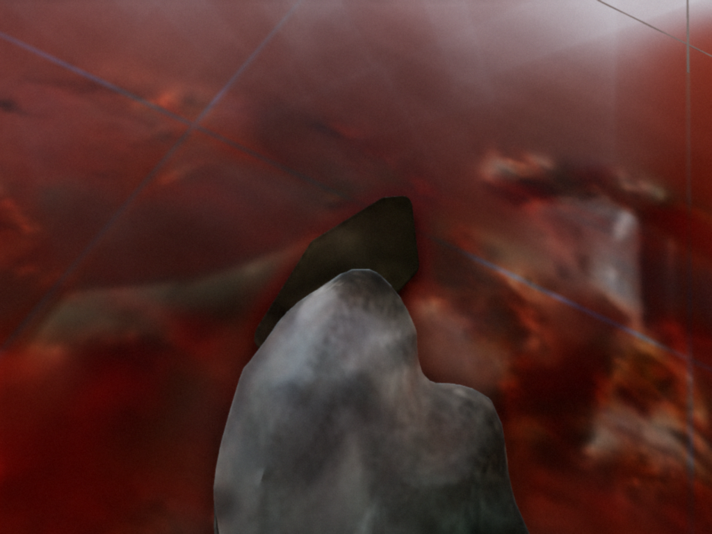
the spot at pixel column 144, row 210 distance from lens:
6 inches
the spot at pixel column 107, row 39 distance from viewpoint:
7 inches
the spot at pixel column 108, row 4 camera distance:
8 inches
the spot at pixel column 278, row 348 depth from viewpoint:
4 inches
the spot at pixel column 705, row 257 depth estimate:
8 inches
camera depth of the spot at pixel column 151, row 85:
7 inches
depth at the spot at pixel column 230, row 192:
7 inches
